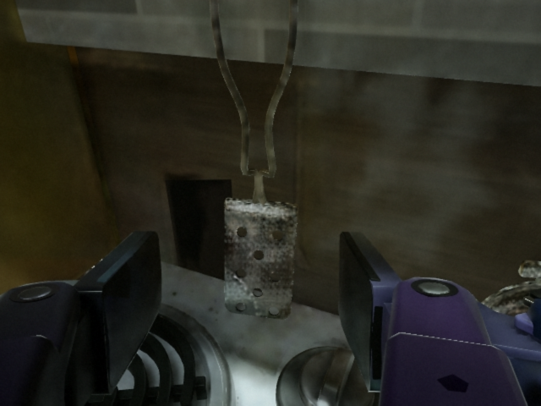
From the viewpoint of this photo, the point at (259, 293) is 26.0 cm away.
Out of the perforated metal plate at pixel (275, 213) and the point at (239, 147), closest to the camera is the perforated metal plate at pixel (275, 213).
Relative to the camera, the point at (306, 377) sits at a depth of 19.5 cm.
From the lens, the point at (153, 372) is about 20.5 cm away.
